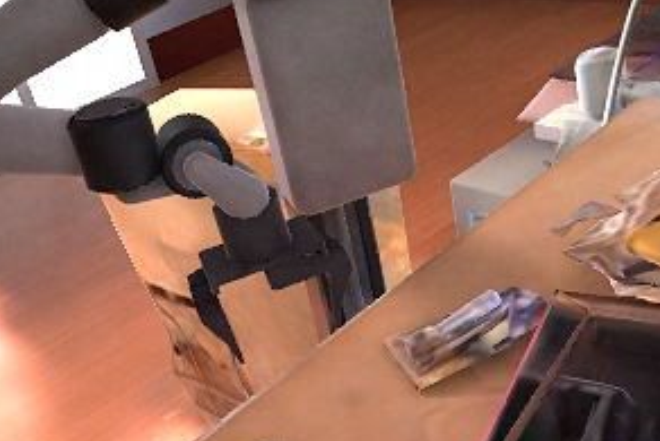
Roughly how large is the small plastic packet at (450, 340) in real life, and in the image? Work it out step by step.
True size ≈ 18.0 cm
Opposite edges: (399, 366), (539, 295)
Size in the image = √((539 − 399)² + (366 − 295)²) = 157 px
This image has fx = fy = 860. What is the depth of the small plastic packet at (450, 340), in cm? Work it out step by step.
Depth = focal length × true size ÷ size in the image = 860 × 18.0 ÷ 157 = 98.6 cm
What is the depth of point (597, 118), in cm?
208.4
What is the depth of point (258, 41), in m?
0.97
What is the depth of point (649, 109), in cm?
139.7
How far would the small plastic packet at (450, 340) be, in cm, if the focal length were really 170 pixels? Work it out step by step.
Depth = focal length × true size ÷ size in the image = 170 × 18.0 ÷ 157 = 19.5 cm
